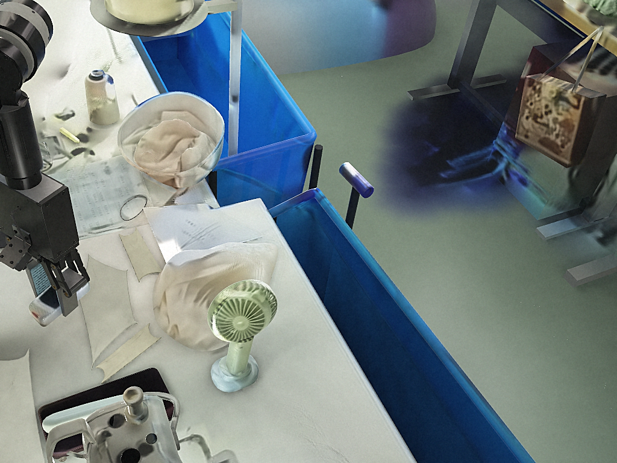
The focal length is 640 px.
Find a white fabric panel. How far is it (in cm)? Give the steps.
Location: (103, 329)
Opposite edges: (83, 313), (130, 305)
Apparent size = √((130 - 83)² + (313 - 305)²) = 48 px
Actual size ≈ 6.6 cm
Depth = focal length · actual size / apparent size = 640 · 6.6 / 48 = 88.0 cm
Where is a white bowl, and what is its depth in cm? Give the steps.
Location: (131, 126)
Opposite edges: (119, 127), (223, 140)
Apparent size = √((223 - 119)² + (140 - 127)²) = 105 px
Actual size ≈ 19.3 cm
Depth = focal length · actual size / apparent size = 640 · 19.3 / 105 = 117.6 cm
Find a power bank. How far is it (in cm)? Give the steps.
Location: (47, 305)
Opposite edges: (37, 296), (56, 318)
Apparent size = √((56 - 37)² + (318 - 296)²) = 29 px
Actual size ≈ 3.9 cm
Depth = focal length · actual size / apparent size = 640 · 3.9 / 29 = 86.1 cm
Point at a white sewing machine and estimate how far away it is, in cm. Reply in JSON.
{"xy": [125, 422], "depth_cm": 56.7}
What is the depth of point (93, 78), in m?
1.168
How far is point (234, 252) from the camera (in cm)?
93.4
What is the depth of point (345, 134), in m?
2.555
